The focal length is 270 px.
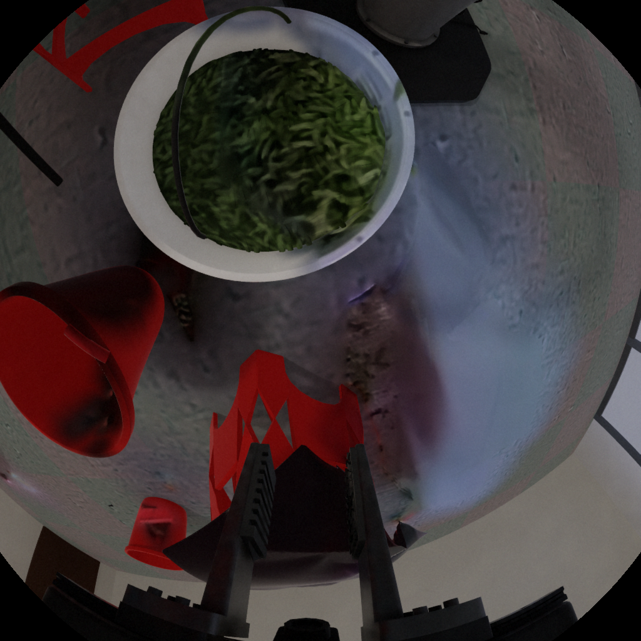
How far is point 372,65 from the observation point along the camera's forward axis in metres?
0.251

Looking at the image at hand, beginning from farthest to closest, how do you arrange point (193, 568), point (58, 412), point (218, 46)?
1. point (58, 412)
2. point (193, 568)
3. point (218, 46)

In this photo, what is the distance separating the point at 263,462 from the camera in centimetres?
8.6

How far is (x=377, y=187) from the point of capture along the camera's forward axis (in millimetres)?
352

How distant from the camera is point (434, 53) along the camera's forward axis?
383 millimetres

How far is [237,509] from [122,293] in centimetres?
44.6

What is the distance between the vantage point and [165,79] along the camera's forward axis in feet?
0.743

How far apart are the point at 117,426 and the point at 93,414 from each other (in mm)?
97

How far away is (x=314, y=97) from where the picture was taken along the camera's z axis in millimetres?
302

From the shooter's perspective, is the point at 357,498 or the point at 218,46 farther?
the point at 218,46

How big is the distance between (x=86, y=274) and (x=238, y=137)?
0.345 meters

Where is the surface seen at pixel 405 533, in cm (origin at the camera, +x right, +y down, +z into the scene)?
(18.9, 47.5, 45.9)

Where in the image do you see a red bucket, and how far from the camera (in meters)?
(52, 365), 0.346 meters

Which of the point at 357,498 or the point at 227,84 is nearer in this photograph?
the point at 357,498

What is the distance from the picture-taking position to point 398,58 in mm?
389

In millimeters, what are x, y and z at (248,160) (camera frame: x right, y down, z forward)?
(-97, -214, 314)

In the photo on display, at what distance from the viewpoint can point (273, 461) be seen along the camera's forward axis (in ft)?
1.373

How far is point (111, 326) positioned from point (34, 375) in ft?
0.846
